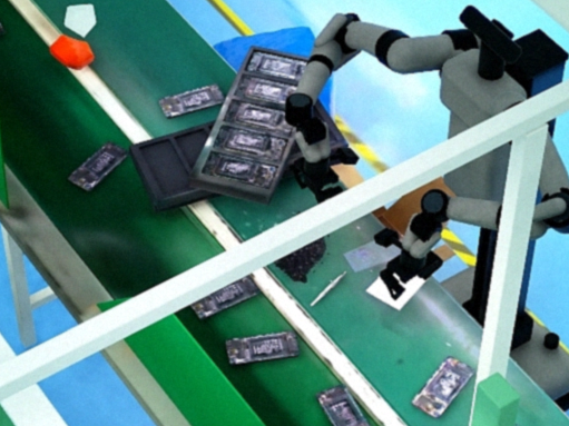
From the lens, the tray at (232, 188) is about 434 centimetres away.
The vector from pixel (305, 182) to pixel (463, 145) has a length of 133 centimetres.
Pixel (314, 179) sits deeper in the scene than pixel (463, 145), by 129 centimetres.
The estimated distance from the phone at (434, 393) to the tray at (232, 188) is 73 centimetres.
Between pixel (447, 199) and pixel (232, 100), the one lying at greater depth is pixel (232, 100).
